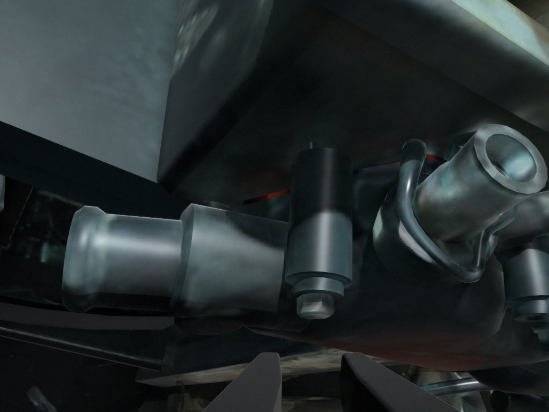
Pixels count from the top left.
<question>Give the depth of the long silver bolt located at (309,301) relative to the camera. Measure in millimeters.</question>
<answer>107 mm</answer>
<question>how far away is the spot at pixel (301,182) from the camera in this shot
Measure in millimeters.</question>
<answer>115 mm</answer>
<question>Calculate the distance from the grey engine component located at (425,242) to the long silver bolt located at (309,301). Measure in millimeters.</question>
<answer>29 mm</answer>
